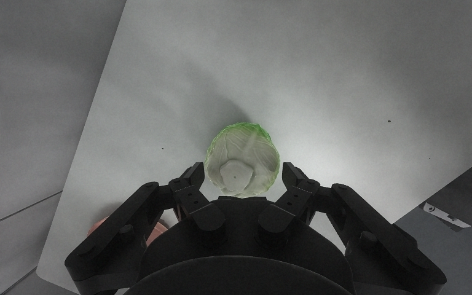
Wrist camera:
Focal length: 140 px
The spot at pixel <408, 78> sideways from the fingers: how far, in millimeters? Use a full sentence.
The horizontal offset in the image from the tool tip to the spot at pixel <408, 78> is 245 millimetres right.
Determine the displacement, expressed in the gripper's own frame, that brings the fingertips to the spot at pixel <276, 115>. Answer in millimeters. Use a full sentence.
Measured from the fingertips in the gripper's own frame, the spot at pixel <276, 115> lies 55 millimetres right, 53 millimetres up and 95 millimetres forward.
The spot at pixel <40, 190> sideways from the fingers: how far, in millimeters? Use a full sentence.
The horizontal offset in the image from the tool tip to the spot at pixel <40, 190> is 375 millimetres left.
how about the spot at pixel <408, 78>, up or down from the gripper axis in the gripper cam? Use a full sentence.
Aiming the end effector at the spot at pixel <408, 78> requires, in the camera image, a move up.
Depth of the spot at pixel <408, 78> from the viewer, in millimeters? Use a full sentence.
The distance from the camera to the spot at pixel <408, 78> is 204 millimetres.
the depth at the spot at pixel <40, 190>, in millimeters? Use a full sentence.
From where the picture was taken, the spot at pixel <40, 190> is about 256 millimetres away.
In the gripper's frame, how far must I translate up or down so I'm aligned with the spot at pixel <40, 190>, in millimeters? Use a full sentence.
The up/down offset of the spot at pixel <40, 190> from the tool axis, in gripper coordinates, is 84 millimetres down.
